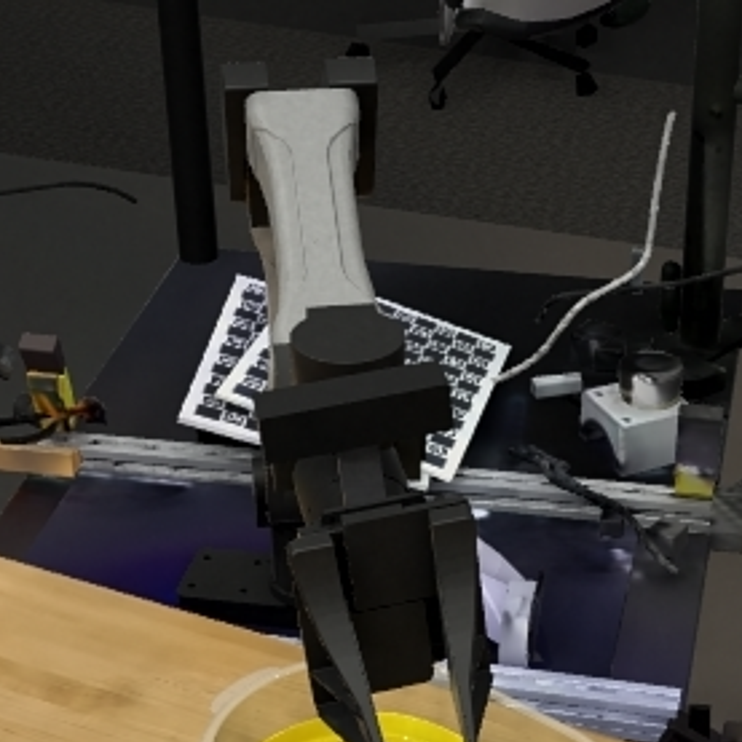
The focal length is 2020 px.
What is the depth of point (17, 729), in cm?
123.3
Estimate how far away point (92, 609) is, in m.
1.342
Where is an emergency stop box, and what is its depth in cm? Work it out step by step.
Pixel: (649, 405)
Opposite edges: (629, 473), (637, 350)
Size in pixels = √((637 − 629)² + (473 − 350)²) = 123 px
Real size ≈ 10.7 cm
Depth = focal length × real size / size in pixels = 2020 × 10.7 / 123 = 175.7 cm
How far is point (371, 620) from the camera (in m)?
0.974
